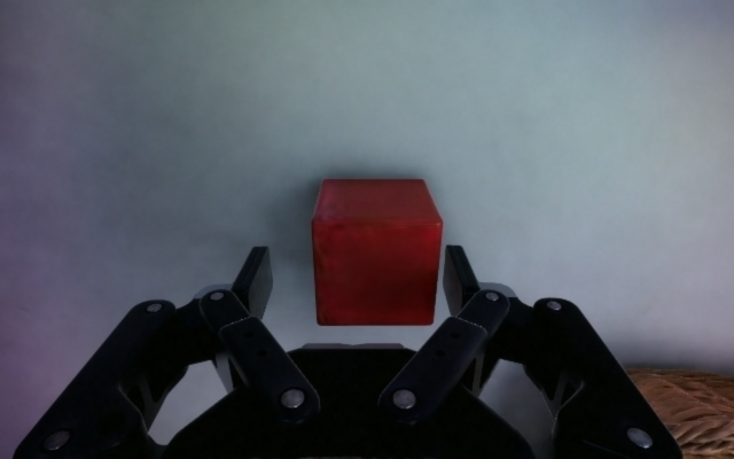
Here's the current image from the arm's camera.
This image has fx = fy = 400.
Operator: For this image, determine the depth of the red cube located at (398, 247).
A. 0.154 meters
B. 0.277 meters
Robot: A
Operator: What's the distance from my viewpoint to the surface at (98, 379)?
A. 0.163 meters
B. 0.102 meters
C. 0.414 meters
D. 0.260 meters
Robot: B
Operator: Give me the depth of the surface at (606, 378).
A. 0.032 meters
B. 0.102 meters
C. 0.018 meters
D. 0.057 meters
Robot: B
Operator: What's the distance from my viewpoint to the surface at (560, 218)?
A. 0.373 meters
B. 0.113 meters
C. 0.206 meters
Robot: C
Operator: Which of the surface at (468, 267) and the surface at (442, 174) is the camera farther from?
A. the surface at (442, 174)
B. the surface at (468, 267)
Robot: A
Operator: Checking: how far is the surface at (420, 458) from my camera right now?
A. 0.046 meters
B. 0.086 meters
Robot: B
